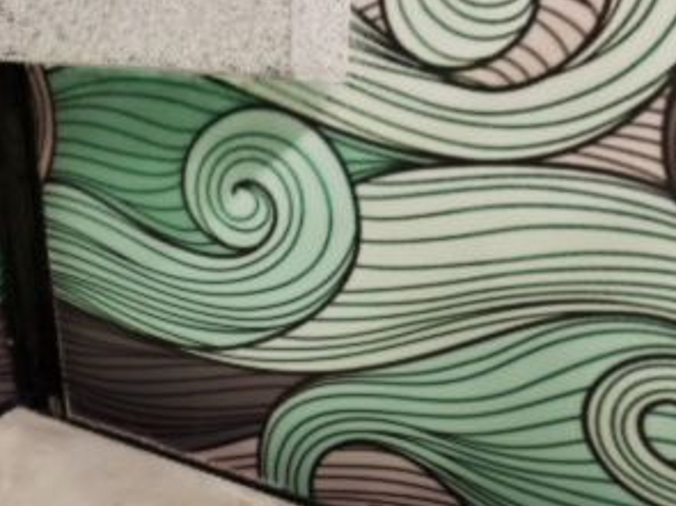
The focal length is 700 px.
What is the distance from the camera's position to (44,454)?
0.49 metres

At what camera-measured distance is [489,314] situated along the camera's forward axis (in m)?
0.45

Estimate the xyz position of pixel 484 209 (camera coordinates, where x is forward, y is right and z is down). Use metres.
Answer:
(0.430, 0.086, -0.026)

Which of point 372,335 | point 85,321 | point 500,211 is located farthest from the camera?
point 85,321

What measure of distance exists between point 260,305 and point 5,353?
0.850ft

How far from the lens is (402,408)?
19.25 inches

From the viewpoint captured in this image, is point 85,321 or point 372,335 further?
point 85,321

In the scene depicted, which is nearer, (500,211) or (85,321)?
(500,211)

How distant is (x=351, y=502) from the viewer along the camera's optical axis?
0.53 metres

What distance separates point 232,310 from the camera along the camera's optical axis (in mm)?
522

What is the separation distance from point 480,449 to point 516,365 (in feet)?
0.22

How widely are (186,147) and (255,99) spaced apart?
0.07m

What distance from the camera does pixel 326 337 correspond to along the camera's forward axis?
1.630 ft

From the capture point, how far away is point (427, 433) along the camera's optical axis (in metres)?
0.49

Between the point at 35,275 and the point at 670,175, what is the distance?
0.48 m

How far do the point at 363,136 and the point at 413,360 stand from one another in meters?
0.15

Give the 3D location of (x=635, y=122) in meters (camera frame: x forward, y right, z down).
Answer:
(0.386, 0.154, -0.068)

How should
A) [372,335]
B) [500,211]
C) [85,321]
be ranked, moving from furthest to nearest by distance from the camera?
[85,321] > [372,335] > [500,211]

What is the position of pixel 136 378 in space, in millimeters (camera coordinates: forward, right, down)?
(582, -173, 108)

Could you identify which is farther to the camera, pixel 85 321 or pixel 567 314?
pixel 85 321

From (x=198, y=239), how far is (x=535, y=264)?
0.779 feet

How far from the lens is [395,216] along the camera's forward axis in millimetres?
452

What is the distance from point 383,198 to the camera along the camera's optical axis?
1.481 ft
